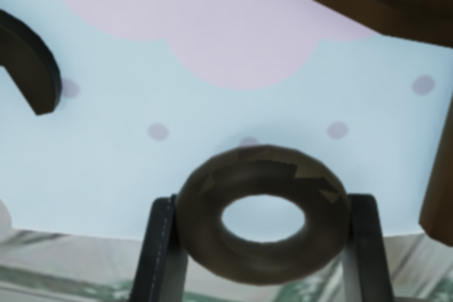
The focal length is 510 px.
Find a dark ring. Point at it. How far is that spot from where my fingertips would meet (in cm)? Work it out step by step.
Where the fingertips would meet: pixel (264, 216), depth ≈ 12.5 cm
Dark ring: pixel (205, 200), depth ≈ 10.6 cm
Ahead = object depth - fingertip depth = 10.6 - 12.5 = -1.9 cm
Right of the fingertips ≈ -1.2 cm
Down from the fingertips ≈ -0.5 cm
Straight-line distance = √(ahead² + right² + down²) = √((-1.9)² + (-1.2)² + (-0.5)²) = 2.3 cm
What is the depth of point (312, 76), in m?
0.12
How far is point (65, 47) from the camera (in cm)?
11.8
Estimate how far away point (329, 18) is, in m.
0.11
